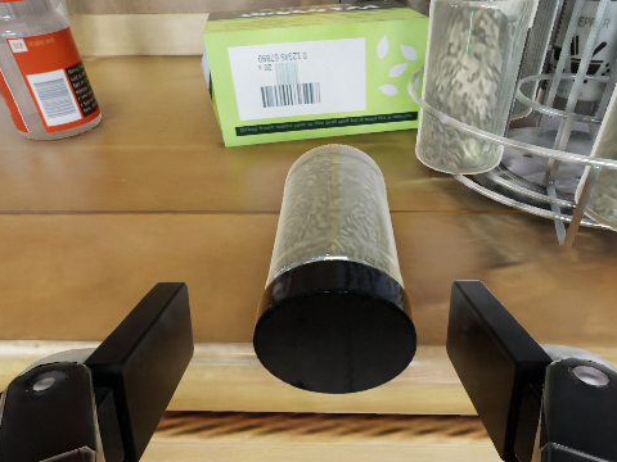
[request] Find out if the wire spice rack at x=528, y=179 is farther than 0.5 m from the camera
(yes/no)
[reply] no
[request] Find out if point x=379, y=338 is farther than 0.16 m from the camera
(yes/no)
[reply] no
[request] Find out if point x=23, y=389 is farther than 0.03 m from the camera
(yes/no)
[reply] yes
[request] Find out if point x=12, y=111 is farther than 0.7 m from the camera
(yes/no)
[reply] no
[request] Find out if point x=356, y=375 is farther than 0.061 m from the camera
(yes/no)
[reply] yes
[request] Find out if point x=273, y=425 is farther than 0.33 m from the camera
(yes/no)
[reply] no
